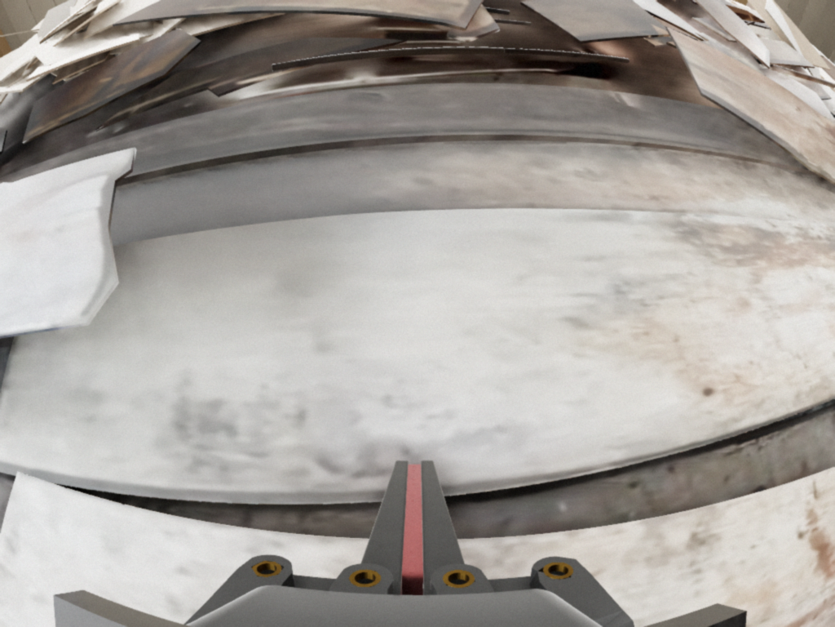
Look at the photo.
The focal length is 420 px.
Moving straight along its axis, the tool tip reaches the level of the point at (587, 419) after 1.7 cm.
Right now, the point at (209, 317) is 12.1 cm from the gripper tips.
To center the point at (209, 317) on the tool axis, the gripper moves 9.6 cm to the left and 6.3 cm up.
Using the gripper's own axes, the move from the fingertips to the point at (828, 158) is 38.1 cm to the right, 20.7 cm up and 9.7 cm forward.
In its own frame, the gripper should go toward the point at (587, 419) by 7.2 cm to the right and 2.1 cm up.
